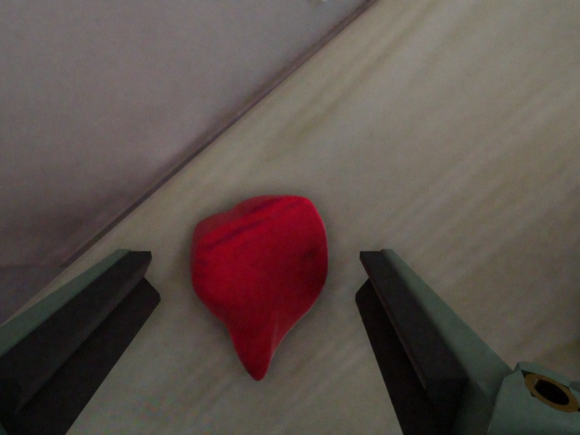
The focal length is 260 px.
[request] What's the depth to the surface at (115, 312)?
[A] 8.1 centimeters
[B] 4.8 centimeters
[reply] A
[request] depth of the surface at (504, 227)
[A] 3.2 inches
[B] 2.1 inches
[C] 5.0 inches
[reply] C
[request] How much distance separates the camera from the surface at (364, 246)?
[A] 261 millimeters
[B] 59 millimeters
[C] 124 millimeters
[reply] C
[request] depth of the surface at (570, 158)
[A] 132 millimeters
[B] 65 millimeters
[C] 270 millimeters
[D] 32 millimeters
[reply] A
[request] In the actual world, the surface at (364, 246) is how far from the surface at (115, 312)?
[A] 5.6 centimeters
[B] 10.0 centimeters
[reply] B
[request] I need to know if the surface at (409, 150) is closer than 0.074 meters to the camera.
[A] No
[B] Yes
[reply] A
